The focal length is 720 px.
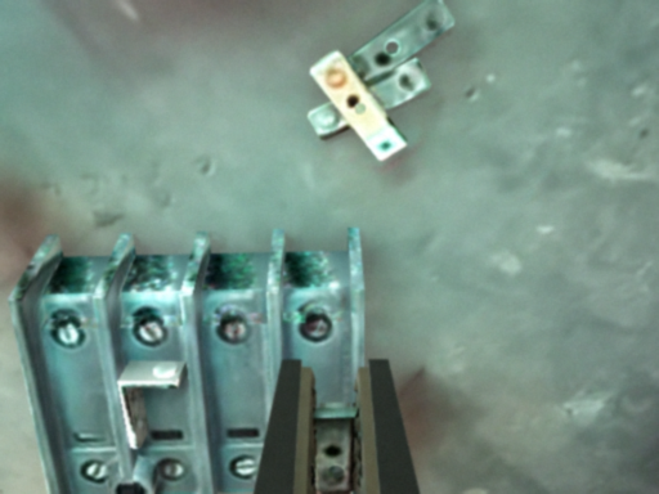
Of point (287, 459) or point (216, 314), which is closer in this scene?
point (287, 459)

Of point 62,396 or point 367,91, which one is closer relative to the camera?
point 367,91

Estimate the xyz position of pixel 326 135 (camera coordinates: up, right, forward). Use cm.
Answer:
(2.7, -0.1, 17.6)

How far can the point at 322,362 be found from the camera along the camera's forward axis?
0.18 metres

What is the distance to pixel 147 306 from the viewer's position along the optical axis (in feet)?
0.60

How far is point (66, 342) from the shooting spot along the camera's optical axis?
182 millimetres

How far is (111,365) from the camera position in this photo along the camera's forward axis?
0.577ft

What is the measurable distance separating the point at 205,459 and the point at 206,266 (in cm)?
5.1

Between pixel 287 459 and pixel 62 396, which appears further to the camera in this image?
pixel 62 396

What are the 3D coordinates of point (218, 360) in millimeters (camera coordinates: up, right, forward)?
(-29, -29, 185)

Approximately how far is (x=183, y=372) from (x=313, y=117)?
2.80 inches

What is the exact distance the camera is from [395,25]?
0.531 feet

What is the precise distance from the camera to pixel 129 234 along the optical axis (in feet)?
0.63

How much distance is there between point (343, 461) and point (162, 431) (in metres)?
0.06

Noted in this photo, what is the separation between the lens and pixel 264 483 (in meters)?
0.11

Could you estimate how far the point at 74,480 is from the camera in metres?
0.20
